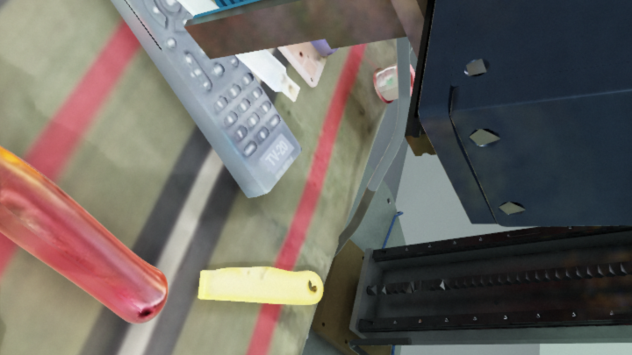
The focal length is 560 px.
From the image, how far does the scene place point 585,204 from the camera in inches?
4.60

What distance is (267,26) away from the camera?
18.4cm

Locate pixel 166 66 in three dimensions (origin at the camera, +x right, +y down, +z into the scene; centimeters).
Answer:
(-7.1, -5.3, 25.7)

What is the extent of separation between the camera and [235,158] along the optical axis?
27.5 centimetres

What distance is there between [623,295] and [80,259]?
67.3 cm

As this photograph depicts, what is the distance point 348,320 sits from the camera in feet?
2.969

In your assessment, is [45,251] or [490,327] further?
[490,327]

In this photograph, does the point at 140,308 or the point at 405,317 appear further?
the point at 405,317

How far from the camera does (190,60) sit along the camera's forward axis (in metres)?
0.262

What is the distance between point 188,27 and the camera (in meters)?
0.195

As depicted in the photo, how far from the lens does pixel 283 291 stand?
0.299 meters

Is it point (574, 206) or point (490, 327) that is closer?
point (574, 206)

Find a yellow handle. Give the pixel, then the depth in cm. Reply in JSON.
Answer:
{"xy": [278, 280], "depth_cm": 29.7}

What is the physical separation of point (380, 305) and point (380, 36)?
767mm

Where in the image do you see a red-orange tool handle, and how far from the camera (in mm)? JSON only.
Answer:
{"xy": [2, 189], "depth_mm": 176}

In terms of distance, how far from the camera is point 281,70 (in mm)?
232

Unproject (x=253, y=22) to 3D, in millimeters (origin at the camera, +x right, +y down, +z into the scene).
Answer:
(-21, -52, 184)

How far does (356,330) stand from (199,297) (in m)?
0.627

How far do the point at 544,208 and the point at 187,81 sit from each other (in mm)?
184
